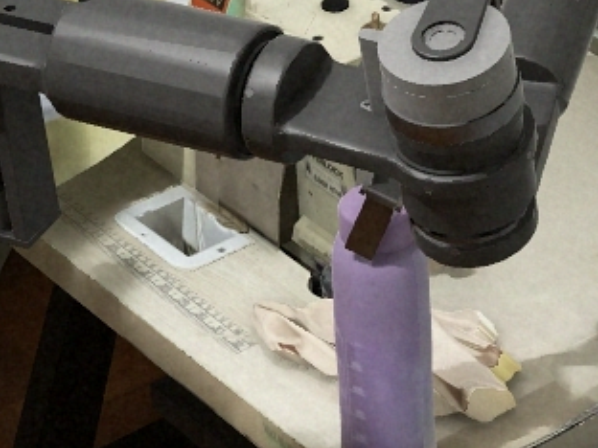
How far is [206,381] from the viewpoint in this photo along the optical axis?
243.0 cm

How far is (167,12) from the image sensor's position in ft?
5.870

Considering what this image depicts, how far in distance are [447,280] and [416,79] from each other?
85.7 cm

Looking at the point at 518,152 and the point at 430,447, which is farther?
the point at 430,447

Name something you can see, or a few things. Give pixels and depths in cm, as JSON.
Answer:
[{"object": "purple water bottle", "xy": [367, 297], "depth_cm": 218.3}]

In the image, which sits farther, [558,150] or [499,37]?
[558,150]

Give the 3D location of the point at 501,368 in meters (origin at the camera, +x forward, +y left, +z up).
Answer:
(2.385, -0.158, -0.113)

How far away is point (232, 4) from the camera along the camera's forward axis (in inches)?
99.21

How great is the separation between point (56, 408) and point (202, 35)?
166.6 cm

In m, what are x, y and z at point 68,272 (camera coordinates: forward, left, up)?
(2.568, 0.193, -0.041)

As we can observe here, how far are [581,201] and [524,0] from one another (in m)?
0.752

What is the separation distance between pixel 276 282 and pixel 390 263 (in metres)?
0.355

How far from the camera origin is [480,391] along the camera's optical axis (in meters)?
2.348

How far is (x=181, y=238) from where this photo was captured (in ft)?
8.651

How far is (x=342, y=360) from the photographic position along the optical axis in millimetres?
2234

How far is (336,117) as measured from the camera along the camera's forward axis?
1.746 meters

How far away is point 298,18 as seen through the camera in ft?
8.232

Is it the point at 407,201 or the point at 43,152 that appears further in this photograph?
the point at 43,152
